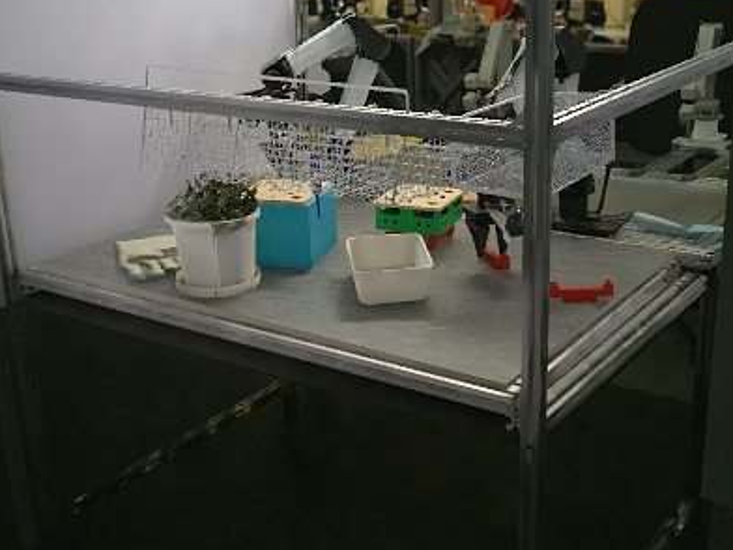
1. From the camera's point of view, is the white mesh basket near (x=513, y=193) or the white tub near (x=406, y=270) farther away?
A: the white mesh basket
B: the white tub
B
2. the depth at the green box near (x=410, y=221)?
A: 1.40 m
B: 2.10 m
B
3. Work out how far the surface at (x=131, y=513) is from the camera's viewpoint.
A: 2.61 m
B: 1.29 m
A
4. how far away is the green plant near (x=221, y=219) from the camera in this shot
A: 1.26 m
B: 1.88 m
B
